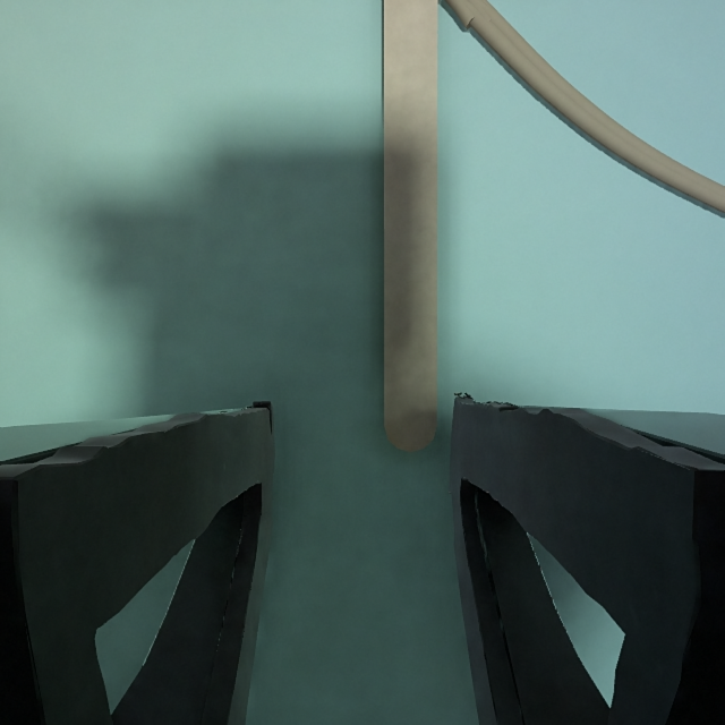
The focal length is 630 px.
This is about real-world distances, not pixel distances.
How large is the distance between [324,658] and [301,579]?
1.6 cm

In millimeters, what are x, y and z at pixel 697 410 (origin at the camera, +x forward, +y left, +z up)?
(115, -62, -9)

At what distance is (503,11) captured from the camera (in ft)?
0.375

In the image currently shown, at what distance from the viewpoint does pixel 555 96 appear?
0.366 ft

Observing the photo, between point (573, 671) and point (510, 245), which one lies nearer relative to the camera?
point (573, 671)

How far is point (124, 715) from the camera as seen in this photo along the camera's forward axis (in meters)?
0.064

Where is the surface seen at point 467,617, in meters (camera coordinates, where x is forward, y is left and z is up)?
(0.079, -0.013, -0.032)

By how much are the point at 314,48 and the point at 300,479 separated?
8.0 cm

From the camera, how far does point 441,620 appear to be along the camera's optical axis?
118mm

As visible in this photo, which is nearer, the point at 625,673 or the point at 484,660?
the point at 625,673

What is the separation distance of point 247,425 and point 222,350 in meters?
0.048

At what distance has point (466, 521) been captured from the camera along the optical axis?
0.271 ft

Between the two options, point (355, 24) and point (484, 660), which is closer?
point (484, 660)

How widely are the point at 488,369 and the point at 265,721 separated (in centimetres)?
7.9

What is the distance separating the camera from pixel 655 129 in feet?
0.375

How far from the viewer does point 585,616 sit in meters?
0.117

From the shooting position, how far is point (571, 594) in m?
0.117
